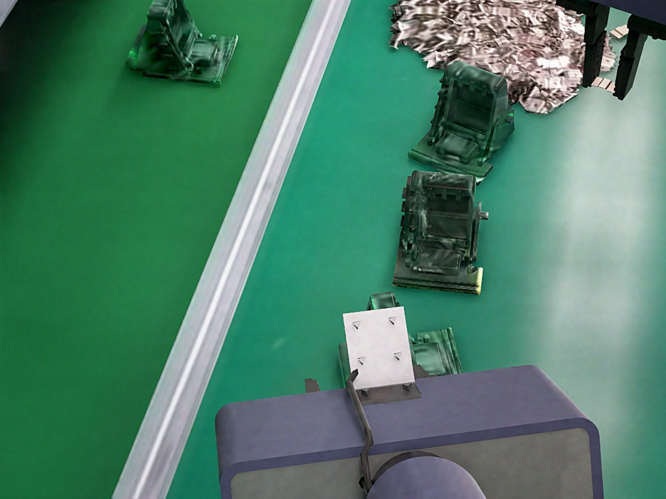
far object the black l-shaped component at (437, 255) vs the spot at (420, 23): The spot at (420, 23)
depth to the spot at (428, 275): 91 centimeters
range the spot at (548, 251) to the spot at (428, 275): 8 centimeters
the spot at (333, 436) depth (from camera): 56 centimeters
